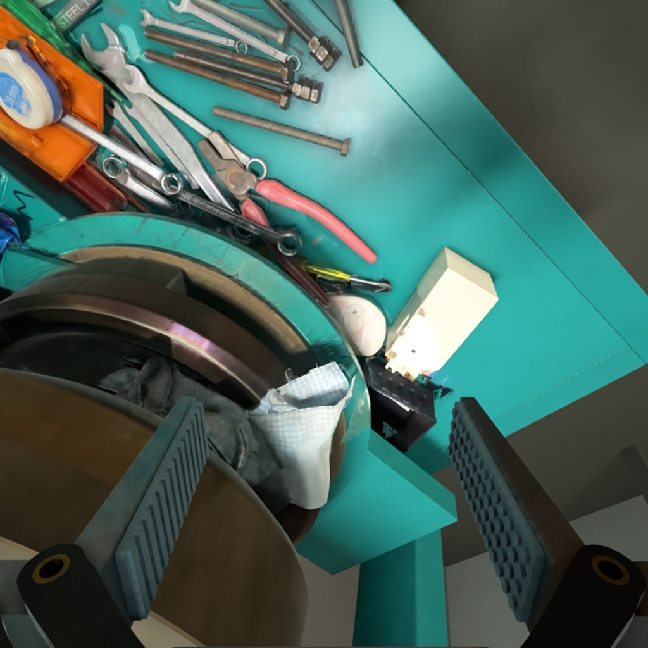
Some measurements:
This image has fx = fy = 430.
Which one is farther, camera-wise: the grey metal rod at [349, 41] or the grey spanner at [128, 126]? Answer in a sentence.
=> My answer is the grey spanner.
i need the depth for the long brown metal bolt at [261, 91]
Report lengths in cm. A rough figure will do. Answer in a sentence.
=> I'd say 43 cm.
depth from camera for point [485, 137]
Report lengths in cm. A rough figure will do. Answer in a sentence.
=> It's about 43 cm away.
